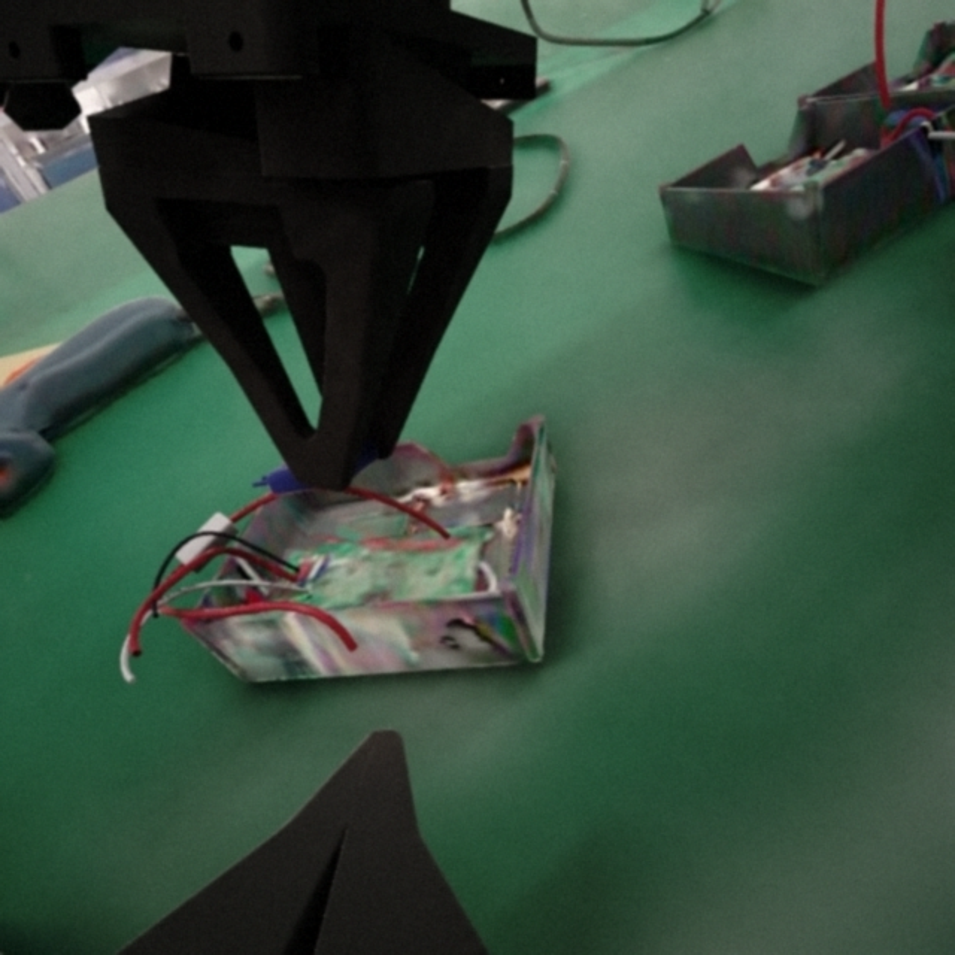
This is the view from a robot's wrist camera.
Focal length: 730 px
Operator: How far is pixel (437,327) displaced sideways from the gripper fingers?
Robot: 5 mm to the right
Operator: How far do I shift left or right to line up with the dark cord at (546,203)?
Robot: 52 mm to the right
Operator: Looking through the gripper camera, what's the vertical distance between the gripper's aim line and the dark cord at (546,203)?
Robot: 84 mm up
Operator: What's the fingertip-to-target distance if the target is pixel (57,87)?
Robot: 180 mm
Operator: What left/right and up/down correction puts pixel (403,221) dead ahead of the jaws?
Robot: 1 mm to the right, 81 mm up
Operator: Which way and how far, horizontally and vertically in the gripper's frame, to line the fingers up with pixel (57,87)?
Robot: 90 mm to the left, 111 mm up
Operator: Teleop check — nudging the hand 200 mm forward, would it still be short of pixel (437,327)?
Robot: no
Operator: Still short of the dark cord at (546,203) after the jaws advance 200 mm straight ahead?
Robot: yes
